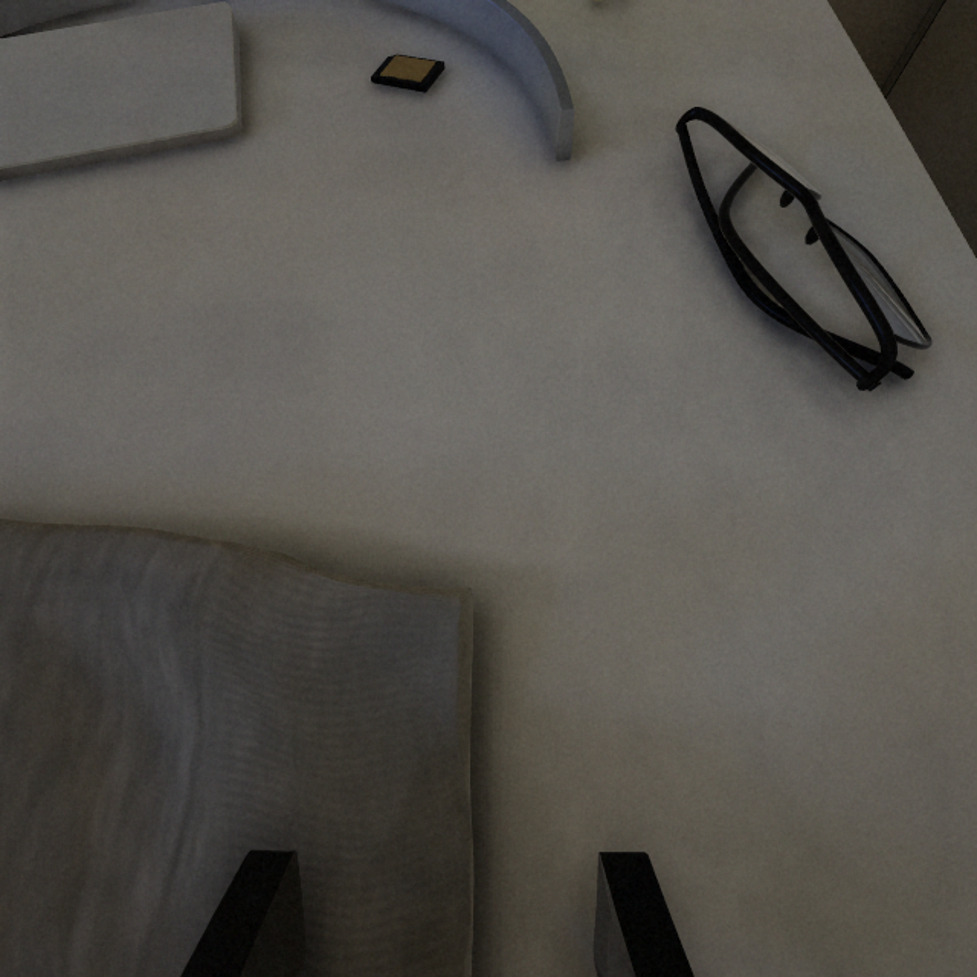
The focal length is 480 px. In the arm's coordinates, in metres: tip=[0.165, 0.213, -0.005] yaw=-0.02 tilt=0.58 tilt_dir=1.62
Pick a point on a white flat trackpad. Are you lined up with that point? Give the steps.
White flat trackpad: pixel (171, 57)
Spot straight below the gripper: (461, 854)
Offset right in the picture ≈ -0.165 m
Offset up in the picture ≈ 0.345 m
Picture right, in the arm's axes = (cos(yaw), sin(yaw)) = (cos(-0.02), sin(-0.02)) = (1.000, -0.020)
Picture up, in the arm's axes = (-sin(yaw), cos(yaw)) = (0.020, 1.000)
Move = offset right × picture right + offset up × picture up = -0.165 × (1.000, -0.020) + 0.345 × (0.020, 1.000) = (-0.158, 0.348) m
Target = tip + move = (0.165, 0.213) + (-0.158, 0.348) = (0.007, 0.561) m
Length of the move = √((-0.158)² + 0.348²) = 0.382 m
Lined up (within 0.02 m)? 0.382 ≥ 0.02, so no
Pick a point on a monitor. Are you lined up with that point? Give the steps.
Monitor: pixel (498, 20)
Spot straight below the gripper: (461, 854)
Offset right in the picture ≈ 0.010 m
Offset up in the picture ≈ 0.344 m
Picture right, in the arm's axes = (cos(yaw), sin(yaw)) = (cos(-0.02), sin(-0.02)) = (1.000, -0.020)
Picture up, in the arm's axes = (-sin(yaw), cos(yaw)) = (0.020, 1.000)
Move = offset right × picture right + offset up × picture up = 0.010 × (1.000, -0.020) + 0.344 × (0.020, 1.000) = (0.017, 0.344) m
Target = tip + move = (0.165, 0.213) + (0.017, 0.344) = (0.182, 0.557) m
Length of the move = √(0.017² + 0.344²) = 0.344 m
Lined up (within 0.02 m)? 0.344 ≥ 0.02, so no
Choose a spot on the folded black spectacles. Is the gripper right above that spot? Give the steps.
Folded black spectacles: pixel (860, 263)
Spot straight below the gripper: (461, 854)
Offset right in the picture ≈ 0.134 m
Offset up in the picture ≈ 0.168 m
Picture right, in the arm's axes = (cos(yaw), sin(yaw)) = (cos(-0.02), sin(-0.02)) = (1.000, -0.020)
Picture up, in the arm's axes = (-sin(yaw), cos(yaw)) = (0.020, 1.000)
Move = offset right × picture right + offset up × picture up = 0.134 × (1.000, -0.020) + 0.168 × (0.020, 1.000) = (0.137, 0.165) m
Target = tip + move = (0.165, 0.213) + (0.137, 0.165) = (0.302, 0.378) m
Length of the move = √(0.137² + 0.165²) = 0.214 m
Lined up (within 0.02 m)? 0.214 ≥ 0.02, so no
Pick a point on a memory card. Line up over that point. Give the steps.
Memory card: pixel (412, 72)
Spot straight below the gripper: (461, 854)
Offset right in the picture ≈ -0.035 m
Offset up in the picture ≈ 0.329 m
Picture right, in the arm's axes = (cos(yaw), sin(yaw)) = (cos(-0.02), sin(-0.02)) = (1.000, -0.020)
Picture up, in the arm's axes = (-sin(yaw), cos(yaw)) = (0.020, 1.000)
Move = offset right × picture right + offset up × picture up = -0.035 × (1.000, -0.020) + 0.329 × (0.020, 1.000) = (-0.028, 0.330) m
Target = tip + move = (0.165, 0.213) + (-0.028, 0.330) = (0.137, 0.543) m
Length of the move = √((-0.028)² + 0.330²) = 0.331 m
Already lined up (within 0.02 m)? 0.331 ≥ 0.02, so no
